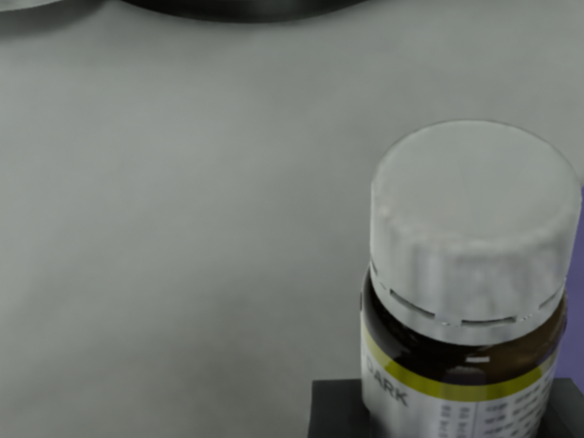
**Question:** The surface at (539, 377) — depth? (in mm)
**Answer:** 92 mm

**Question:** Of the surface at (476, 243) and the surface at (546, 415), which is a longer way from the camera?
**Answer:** the surface at (546, 415)

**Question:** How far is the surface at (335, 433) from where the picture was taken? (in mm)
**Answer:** 98 mm

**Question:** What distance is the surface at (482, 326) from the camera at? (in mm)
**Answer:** 83 mm

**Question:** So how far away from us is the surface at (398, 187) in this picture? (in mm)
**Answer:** 83 mm

